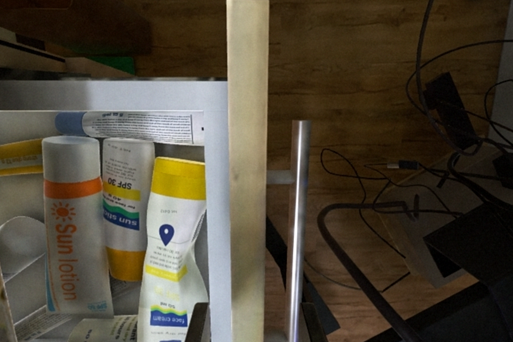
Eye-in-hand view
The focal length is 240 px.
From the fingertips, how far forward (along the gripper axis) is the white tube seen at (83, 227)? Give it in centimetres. 6.1 cm
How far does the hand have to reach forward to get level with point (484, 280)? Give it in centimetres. 8.8 cm
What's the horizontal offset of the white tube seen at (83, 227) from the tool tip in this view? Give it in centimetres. 12.5 cm to the left
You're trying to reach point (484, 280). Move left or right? right
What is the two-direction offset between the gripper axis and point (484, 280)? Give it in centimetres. 21.1 cm to the right, then 4.7 cm down
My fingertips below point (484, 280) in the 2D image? yes
